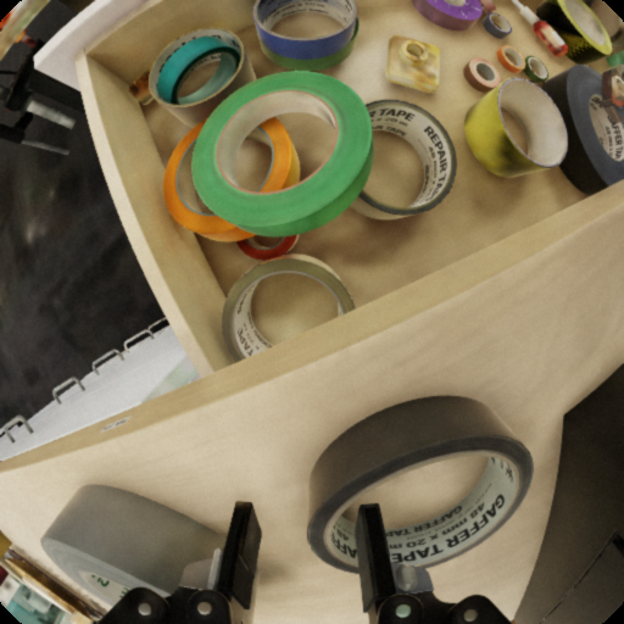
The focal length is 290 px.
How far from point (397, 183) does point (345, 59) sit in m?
0.131

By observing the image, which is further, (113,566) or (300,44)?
(300,44)

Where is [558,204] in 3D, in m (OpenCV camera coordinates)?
(0.269, -0.118, 0.225)

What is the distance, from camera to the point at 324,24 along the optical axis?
0.186 m

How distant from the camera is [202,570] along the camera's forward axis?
0.062 m

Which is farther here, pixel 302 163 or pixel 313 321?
pixel 313 321

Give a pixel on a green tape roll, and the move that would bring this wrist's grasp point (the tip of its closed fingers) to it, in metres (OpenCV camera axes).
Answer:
[349, 115], offset (0.024, -0.192, 0.050)

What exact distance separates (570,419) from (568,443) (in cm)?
1.7

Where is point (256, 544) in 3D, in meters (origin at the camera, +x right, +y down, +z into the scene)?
(-0.021, 0.087, 0.085)

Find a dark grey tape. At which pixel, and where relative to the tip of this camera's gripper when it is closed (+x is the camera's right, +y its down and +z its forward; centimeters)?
(414, 443), offset (3.2, -4.0, -1.7)

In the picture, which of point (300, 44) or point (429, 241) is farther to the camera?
point (429, 241)

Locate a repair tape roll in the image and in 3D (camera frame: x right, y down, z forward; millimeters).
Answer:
(435, 166), at (98, -115, 199)

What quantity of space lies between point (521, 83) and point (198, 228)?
0.294 metres

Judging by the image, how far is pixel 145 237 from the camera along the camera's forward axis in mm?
158

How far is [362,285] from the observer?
0.250 meters

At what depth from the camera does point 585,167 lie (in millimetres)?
178

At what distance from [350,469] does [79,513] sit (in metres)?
0.142

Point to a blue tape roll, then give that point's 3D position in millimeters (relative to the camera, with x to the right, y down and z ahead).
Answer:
[278,46], at (-26, -206, 161)

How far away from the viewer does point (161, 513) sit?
110 millimetres

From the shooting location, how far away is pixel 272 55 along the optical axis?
7.28 inches

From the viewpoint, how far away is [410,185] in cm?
22.8
